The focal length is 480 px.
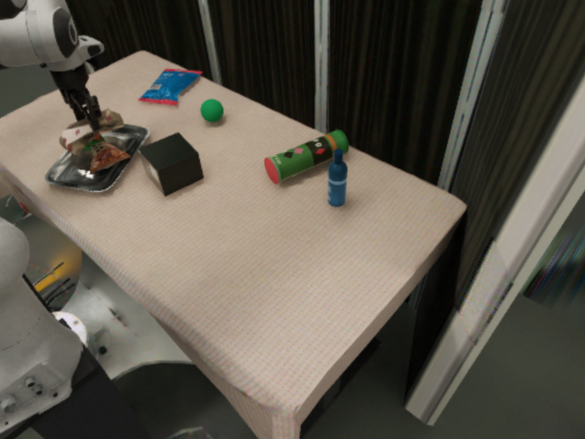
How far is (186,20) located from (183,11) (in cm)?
3.3

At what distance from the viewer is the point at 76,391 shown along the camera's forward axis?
0.85 metres

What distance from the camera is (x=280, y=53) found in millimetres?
1484

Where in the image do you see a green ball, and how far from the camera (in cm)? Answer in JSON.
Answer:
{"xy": [215, 110], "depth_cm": 130.7}

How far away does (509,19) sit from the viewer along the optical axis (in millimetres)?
930

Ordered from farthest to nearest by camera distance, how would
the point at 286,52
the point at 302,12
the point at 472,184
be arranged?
1. the point at 286,52
2. the point at 302,12
3. the point at 472,184

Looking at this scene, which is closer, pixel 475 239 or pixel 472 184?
pixel 475 239

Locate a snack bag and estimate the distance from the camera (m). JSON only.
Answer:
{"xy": [101, 152], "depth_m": 1.204}

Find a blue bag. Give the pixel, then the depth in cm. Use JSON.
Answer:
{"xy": [159, 93], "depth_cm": 142.3}

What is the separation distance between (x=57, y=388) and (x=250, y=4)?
1.16 meters

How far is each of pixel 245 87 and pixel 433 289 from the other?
3.078 ft

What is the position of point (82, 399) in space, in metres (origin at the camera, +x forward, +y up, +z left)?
(0.875, -0.329, 0.383)

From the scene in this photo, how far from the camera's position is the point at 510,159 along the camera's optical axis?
0.83 metres

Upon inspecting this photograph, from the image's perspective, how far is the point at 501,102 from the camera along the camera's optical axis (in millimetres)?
932

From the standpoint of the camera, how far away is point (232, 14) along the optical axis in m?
1.52

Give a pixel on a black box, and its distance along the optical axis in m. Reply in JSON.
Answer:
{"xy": [170, 153], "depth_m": 1.129}

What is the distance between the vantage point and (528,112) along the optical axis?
77.7 cm

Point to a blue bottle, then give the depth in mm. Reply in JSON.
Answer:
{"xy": [338, 197], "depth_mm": 1082}

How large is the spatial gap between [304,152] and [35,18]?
0.61m

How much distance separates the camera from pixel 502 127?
0.91 metres

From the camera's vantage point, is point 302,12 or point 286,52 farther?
point 286,52

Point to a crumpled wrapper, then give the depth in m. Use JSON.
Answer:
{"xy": [111, 119], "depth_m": 1.192}

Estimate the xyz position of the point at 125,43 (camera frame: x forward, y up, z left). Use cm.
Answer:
(182.5, 67.0, 63.6)
